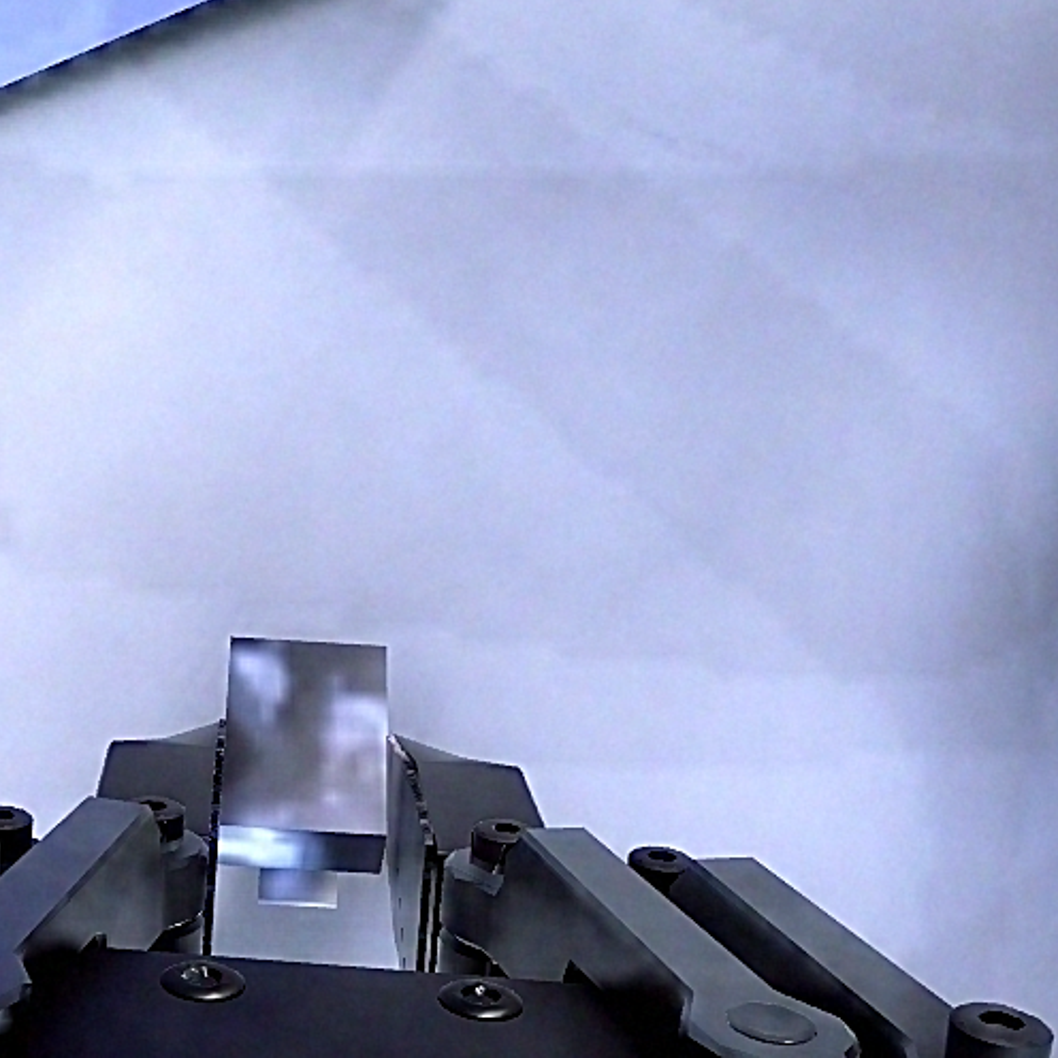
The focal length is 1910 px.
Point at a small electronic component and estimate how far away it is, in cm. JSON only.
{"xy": [312, 736], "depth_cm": 22.3}
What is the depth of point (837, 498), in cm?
30.6
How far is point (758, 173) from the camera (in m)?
0.36
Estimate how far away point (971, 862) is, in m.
0.26
